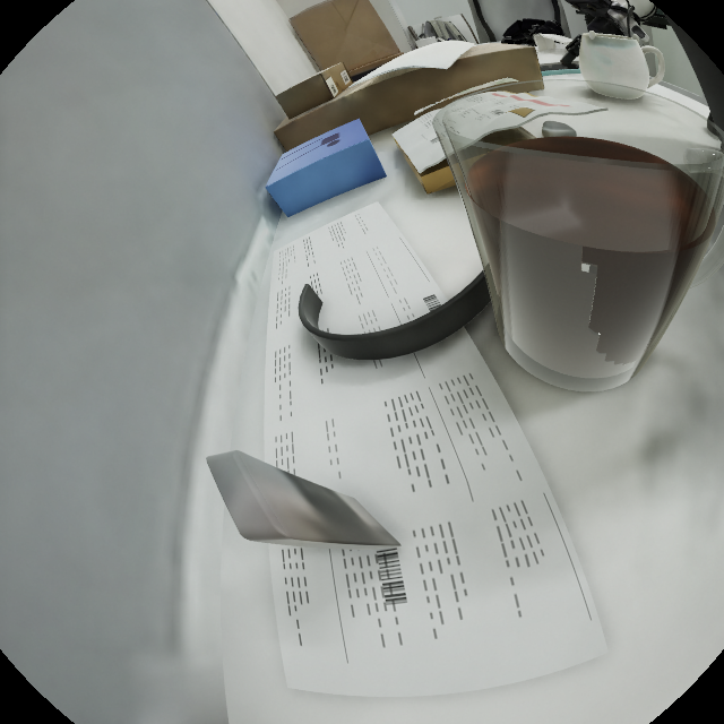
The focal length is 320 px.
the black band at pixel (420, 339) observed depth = 16.3 cm
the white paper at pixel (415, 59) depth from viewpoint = 30.1 cm
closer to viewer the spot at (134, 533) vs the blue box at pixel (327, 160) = The spot at (134, 533)
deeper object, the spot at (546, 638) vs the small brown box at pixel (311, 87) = The small brown box at pixel (311, 87)
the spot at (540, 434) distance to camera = 12.3 cm
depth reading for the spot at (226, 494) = 7.3 cm
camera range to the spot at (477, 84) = 33.6 cm
